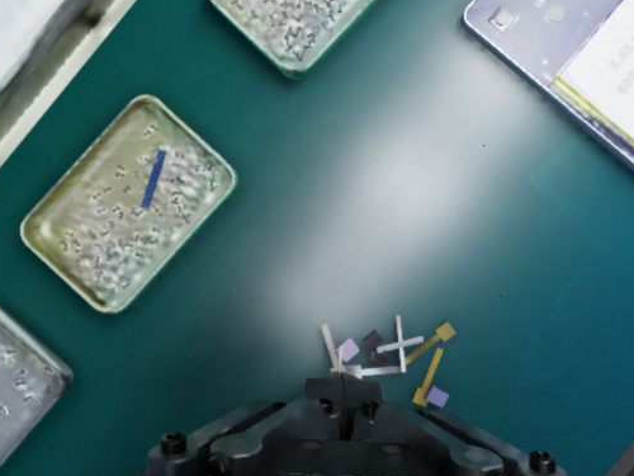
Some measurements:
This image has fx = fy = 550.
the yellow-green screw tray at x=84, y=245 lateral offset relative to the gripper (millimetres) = 120 to the left
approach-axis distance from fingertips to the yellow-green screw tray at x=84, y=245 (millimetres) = 34
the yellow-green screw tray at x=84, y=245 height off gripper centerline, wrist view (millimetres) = 53 up
